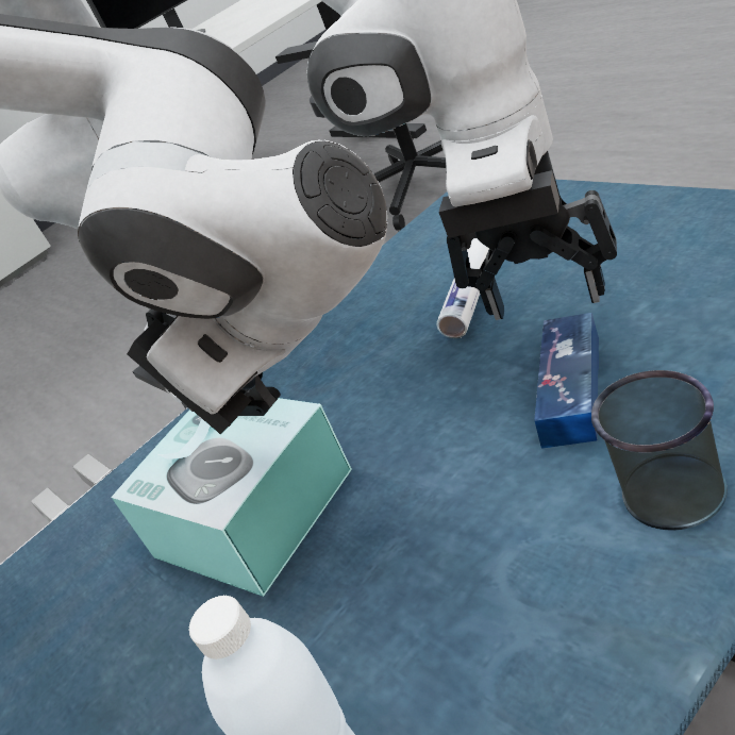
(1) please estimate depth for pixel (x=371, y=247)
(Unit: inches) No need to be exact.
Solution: 19
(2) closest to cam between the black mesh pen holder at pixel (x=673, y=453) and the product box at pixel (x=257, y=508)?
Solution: black mesh pen holder
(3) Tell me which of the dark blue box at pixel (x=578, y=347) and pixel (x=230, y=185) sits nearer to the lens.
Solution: pixel (x=230, y=185)
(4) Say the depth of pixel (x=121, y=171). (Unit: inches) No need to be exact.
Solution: 18
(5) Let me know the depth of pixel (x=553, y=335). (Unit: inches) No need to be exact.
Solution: 34
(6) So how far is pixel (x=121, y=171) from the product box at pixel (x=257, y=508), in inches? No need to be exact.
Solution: 15
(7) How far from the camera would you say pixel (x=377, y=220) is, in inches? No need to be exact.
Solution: 19
